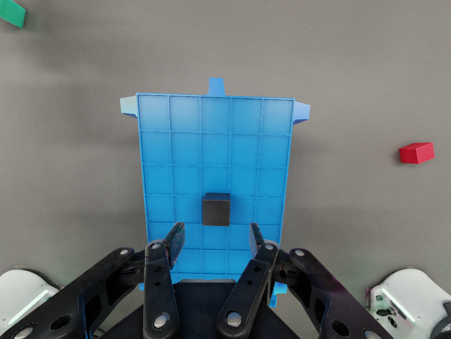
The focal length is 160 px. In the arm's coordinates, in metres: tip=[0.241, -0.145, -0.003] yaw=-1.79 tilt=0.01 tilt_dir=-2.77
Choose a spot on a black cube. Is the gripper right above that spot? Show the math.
Black cube: pixel (219, 215)
Spot straight below the gripper: (220, 213)
Offset right in the image ~ -0.002 m
Offset up in the image ~ -0.002 m
Image right, in the arm's axes = (cos(yaw), sin(yaw)) = (cos(-1.79), sin(-1.79)) = (-0.217, -0.976)
Image up, in the arm's axes = (-sin(yaw), cos(yaw)) = (0.976, -0.217)
Move = offset right * image right + offset up * image up = -0.002 * (-0.217, -0.976) + (-0.002) * (0.976, -0.217) = (-0.002, 0.002) m
Target = tip + move = (0.241, -0.145) + (-0.002, 0.002) = (0.239, -0.143) m
Distance to move = sqrt((-0.002)**2 + 0.002**2) = 0.003 m
Lined up (within 0.02 m)? 0.003 < 0.02, so yes
